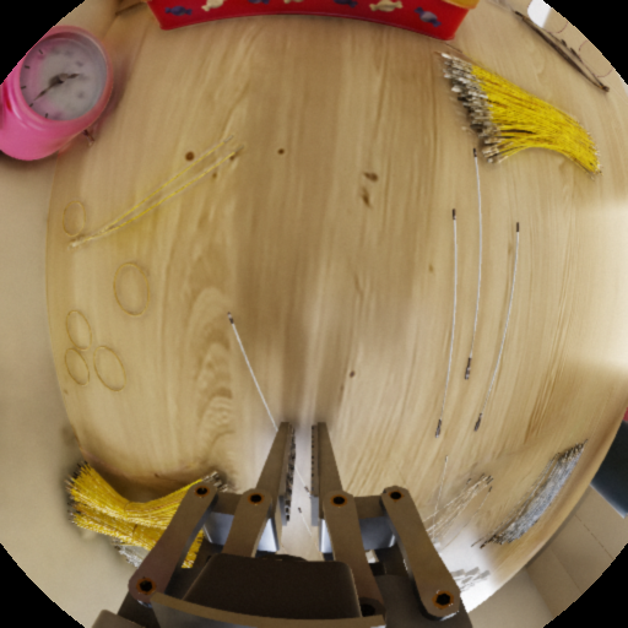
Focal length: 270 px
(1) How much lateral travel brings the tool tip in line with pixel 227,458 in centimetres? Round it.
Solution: 5 to the left
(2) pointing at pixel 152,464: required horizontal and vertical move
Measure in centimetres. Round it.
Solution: 11 to the left and 4 down
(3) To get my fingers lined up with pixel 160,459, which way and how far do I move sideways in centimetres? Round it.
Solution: 10 to the left
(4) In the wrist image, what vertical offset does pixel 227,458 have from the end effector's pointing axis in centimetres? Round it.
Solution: 2 down
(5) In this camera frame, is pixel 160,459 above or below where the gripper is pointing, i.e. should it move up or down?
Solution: down
